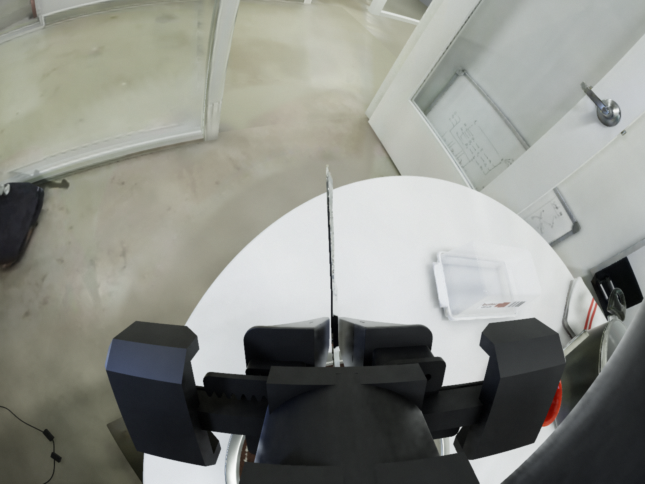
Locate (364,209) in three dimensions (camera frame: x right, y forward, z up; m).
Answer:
(0.058, 0.426, 0.045)

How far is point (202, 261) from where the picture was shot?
1053 millimetres

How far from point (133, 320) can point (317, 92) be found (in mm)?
1553

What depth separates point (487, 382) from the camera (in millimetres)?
98

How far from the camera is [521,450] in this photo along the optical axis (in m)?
0.328

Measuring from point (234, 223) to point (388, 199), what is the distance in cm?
83.4

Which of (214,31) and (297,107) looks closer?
(214,31)

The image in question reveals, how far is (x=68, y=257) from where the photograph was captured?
2.842ft

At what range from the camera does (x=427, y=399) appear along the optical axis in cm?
10.6

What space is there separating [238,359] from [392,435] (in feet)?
0.832

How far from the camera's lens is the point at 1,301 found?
2.246ft

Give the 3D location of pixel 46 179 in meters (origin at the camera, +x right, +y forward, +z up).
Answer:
(-1.157, 0.926, 0.261)

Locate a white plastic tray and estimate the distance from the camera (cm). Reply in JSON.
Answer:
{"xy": [440, 271], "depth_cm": 39.6}

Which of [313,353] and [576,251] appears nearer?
[313,353]

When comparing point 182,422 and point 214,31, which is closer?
point 182,422

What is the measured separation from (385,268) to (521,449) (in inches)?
14.22

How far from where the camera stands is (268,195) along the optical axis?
4.170 feet

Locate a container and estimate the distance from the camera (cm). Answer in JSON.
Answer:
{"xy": [513, 282], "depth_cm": 35.3}

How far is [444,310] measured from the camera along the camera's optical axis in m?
0.391
